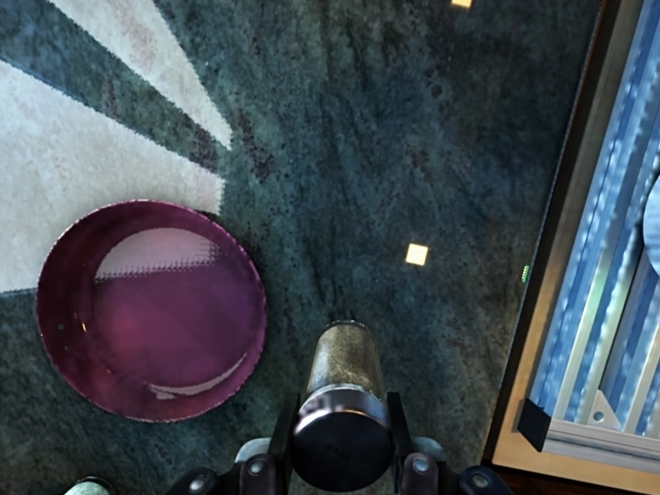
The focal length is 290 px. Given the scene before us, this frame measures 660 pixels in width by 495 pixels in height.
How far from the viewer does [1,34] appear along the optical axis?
0.279m

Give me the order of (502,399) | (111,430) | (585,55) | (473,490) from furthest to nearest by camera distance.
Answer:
(502,399) > (111,430) > (585,55) > (473,490)

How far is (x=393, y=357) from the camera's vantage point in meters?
0.260

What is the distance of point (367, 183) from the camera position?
0.262m

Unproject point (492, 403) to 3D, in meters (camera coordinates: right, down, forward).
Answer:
(0.159, 0.152, 0.256)

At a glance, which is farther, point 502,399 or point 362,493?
point 502,399

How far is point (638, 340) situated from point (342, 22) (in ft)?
1.347

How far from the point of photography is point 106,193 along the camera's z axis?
274 millimetres

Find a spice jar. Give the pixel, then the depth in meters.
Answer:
(349, 343), 0.162 meters

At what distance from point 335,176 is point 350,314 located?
4.85 inches

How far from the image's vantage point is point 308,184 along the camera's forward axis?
265 mm

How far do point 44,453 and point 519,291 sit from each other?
472 mm

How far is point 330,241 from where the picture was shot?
10.38 inches

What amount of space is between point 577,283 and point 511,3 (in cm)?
26.3

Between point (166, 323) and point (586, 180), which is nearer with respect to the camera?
point (166, 323)

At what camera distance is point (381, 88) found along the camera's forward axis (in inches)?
10.29

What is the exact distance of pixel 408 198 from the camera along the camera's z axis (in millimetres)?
260

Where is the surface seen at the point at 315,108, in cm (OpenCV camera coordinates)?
(-0.9, -11.5, 26.4)
